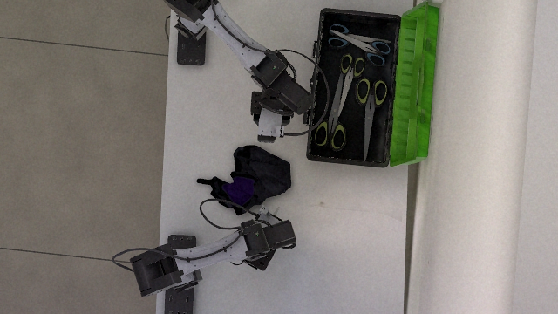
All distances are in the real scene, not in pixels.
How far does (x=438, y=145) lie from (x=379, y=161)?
1.695 ft

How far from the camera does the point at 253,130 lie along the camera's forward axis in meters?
4.598

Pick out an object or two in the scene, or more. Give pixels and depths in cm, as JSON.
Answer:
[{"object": "blue handled scissors", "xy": [347, 32], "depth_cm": 461.7}, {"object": "green handled scissors", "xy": [368, 125], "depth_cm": 459.1}, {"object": "toolbox", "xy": [405, 65], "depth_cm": 452.7}]

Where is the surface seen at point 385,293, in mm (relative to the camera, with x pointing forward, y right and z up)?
(4549, 260, -332)

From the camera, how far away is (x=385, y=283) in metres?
4.552

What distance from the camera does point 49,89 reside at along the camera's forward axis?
17.512 feet

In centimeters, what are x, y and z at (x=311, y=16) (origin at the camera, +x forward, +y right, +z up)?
(463.5, 8.1, 34.9)

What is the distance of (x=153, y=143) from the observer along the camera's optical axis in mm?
5319

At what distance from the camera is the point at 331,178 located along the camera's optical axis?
180.48 inches

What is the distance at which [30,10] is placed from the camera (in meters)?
5.366

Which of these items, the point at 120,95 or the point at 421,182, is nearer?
the point at 421,182

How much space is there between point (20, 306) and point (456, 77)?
1931 millimetres

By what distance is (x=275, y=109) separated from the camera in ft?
14.232

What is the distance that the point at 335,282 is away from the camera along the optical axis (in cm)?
455.2

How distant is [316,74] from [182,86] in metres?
0.337

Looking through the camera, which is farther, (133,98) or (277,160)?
(133,98)

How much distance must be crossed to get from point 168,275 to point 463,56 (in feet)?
2.889

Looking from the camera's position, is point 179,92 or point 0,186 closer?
point 179,92
